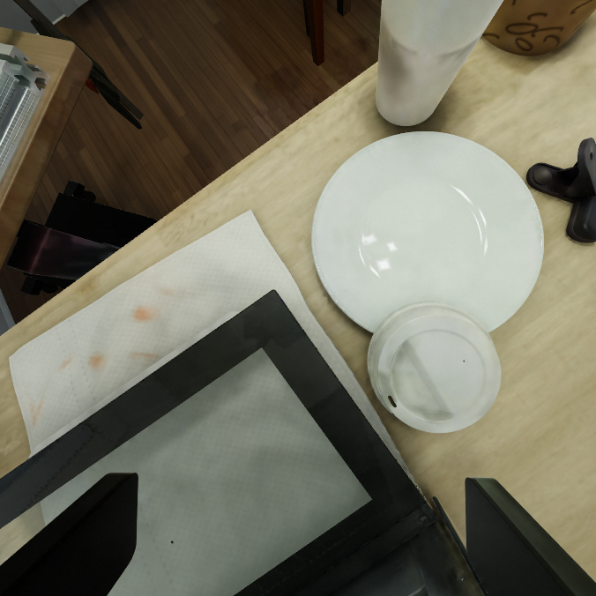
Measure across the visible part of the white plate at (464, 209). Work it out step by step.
Real size: about 17.4 cm
Opposite edges: (311, 232), (543, 232)
Size in the image = 543 - 311 = 232 px
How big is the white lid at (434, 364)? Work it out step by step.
Real size: about 9.0 cm
Opposite edges: (434, 301), (434, 432)
Size in the image = 432 - 301 = 131 px
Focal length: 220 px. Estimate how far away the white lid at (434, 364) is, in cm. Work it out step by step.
Distance = focal length * real size / size in the image = 220 * 9.0 / 131 = 15.1 cm
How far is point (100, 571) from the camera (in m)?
0.048
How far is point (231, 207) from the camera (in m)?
0.212
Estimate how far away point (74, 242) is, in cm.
39.6
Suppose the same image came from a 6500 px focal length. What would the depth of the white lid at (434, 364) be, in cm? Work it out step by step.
Distance = focal length * real size / size in the image = 6500 * 9.0 / 131 = 446.6 cm
